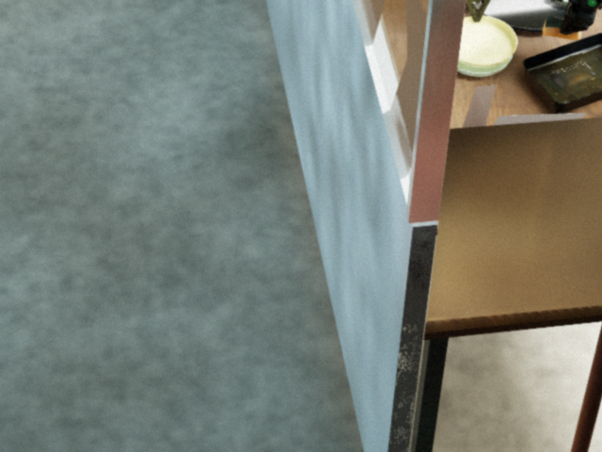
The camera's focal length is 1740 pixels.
Q: If I'm looking through this camera, how far away is the pale yellow plate near <487, 46>?
A) 14.6 ft B) 8.4 ft
A: A
Q: So how far away from us is the black rectangular tray near <594, 72> in this picture?
A) 7.6 ft B) 2.1 ft C) 4.0 ft D) 14.5 ft
A: D
Q: Say the depth of the spot at pixel <546, 231>.
A) 2.6 ft B) 4.4 ft C) 12.1 ft D) 7.3 ft
A: C
Q: ok so the spot at pixel <125, 94> and the spot at pixel <97, 413>, which one is further away from the camera in this shot
A) the spot at pixel <125, 94> B) the spot at pixel <97, 413>
A: A
Q: Which of these is closer to the viewer: the spot at pixel <557, 431> or the spot at pixel <280, 36>?
A) the spot at pixel <280, 36> B) the spot at pixel <557, 431>
A: B
Q: Is the spot at pixel <310, 182> more distant from the camera than 38 ft?
A) Yes B) No
A: B
Q: Along the viewing direction, how far away is the spot at pixel <153, 219>?
A) 130.9 ft B) 16.6 ft C) 65.7 ft D) 33.0 ft
A: B
